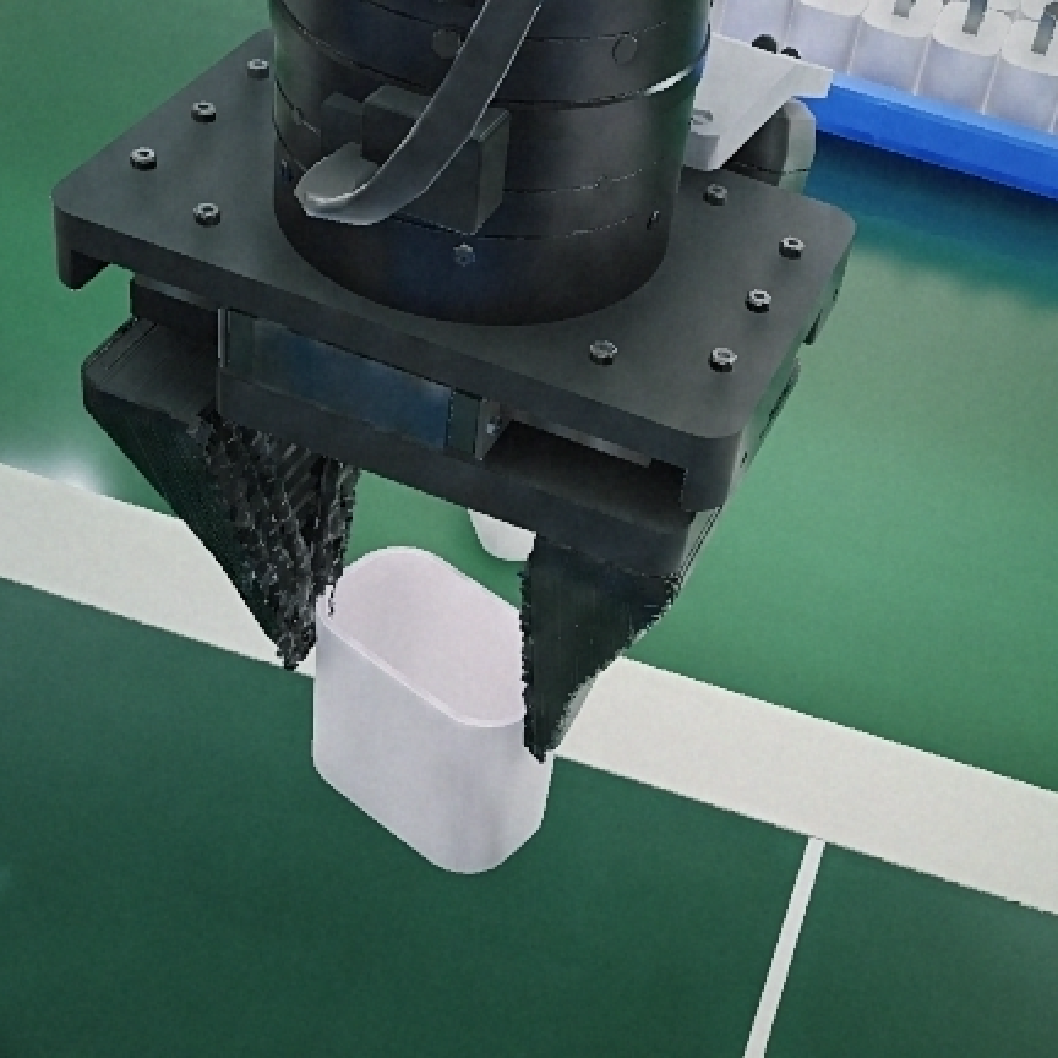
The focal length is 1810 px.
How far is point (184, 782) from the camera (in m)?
0.428
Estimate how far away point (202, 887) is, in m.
0.406
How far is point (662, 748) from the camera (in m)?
0.458
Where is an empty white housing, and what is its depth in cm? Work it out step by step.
Location: (390, 650)
Endpoints: (434, 556), (434, 864)
Size in the image = 864 − 556 = 308 px
Real size ≈ 5.7 cm
Distance = focal length × real size / size in the image = 1810 × 5.7 / 308 = 33.5 cm
